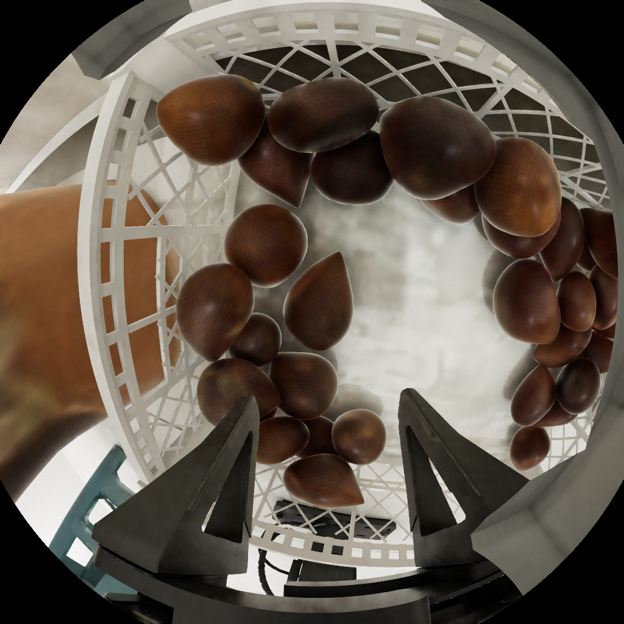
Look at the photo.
**For the log: distance between the brown teardrop at (325, 322) and the spot at (509, 331)? Measure in mm. Just the number.**
134

**From the camera, how far is the spot at (200, 173)? Measure in mm. Just the number.**
129

**Give the 3D distance separating the spot at (200, 173) and the spot at (48, 328). Measure in mm. Just the number.**
145

